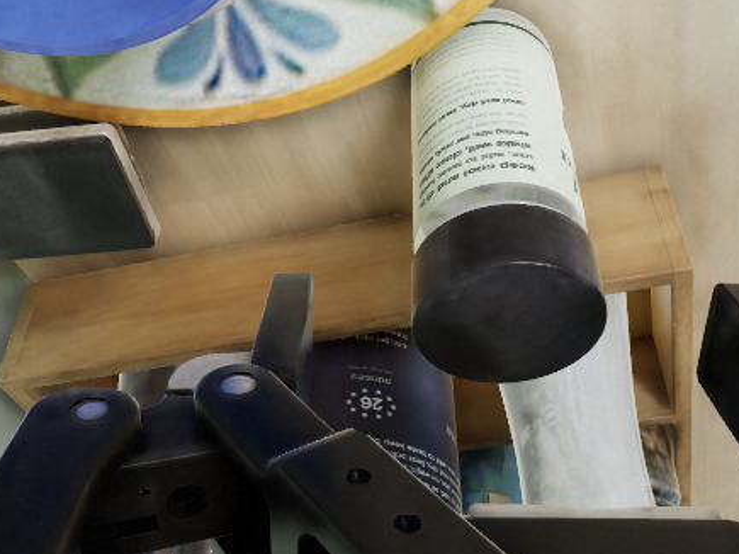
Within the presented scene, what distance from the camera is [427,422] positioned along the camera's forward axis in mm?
309

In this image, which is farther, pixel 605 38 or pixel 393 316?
pixel 393 316

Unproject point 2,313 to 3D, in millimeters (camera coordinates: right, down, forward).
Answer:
(-152, 15, 360)

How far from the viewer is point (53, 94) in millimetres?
275

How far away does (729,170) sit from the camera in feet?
1.05

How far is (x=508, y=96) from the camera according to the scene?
0.776 feet

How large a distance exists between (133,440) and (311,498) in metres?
0.03

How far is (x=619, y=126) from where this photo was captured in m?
0.30

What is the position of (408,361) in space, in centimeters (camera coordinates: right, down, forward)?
(1.5, 3.1, 32.1)

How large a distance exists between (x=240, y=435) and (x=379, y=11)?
17.6cm

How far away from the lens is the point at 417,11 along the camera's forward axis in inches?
9.89

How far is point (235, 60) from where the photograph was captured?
0.875ft

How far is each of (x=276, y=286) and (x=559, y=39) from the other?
0.17 meters

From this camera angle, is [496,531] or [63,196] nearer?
[496,531]

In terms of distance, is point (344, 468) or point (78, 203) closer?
point (344, 468)

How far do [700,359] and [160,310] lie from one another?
0.23m

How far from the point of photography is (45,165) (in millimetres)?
280
